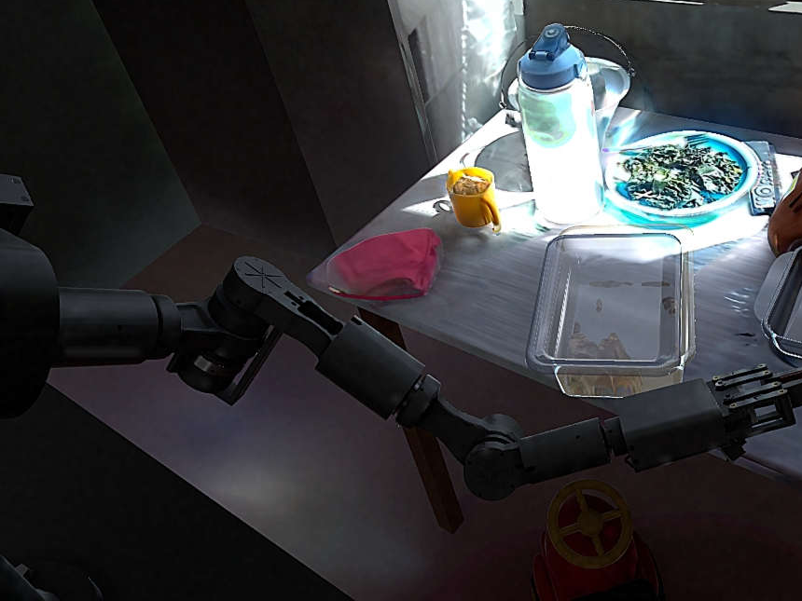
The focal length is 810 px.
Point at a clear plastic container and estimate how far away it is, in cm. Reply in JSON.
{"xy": [640, 301], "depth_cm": 98.9}
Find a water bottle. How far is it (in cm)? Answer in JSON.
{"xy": [567, 112], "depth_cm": 114.9}
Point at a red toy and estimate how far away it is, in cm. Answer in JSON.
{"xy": [624, 565], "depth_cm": 134.5}
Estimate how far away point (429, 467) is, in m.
1.583
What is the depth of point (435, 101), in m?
1.652
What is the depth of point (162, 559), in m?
0.303
